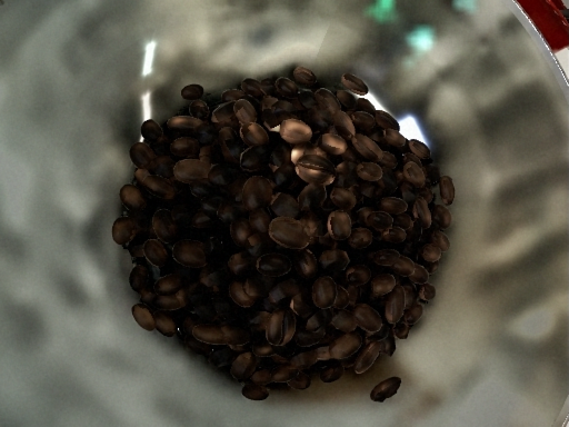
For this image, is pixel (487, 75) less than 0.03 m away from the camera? No
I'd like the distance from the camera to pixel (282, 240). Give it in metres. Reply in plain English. It's roughly 0.081 m from the lens.
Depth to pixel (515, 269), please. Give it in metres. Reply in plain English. Roughly 0.076 m.
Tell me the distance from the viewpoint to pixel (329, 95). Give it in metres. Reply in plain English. Pixel (329, 95) sits about 0.092 m away.
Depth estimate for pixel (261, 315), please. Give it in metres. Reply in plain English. Close to 0.079 m.
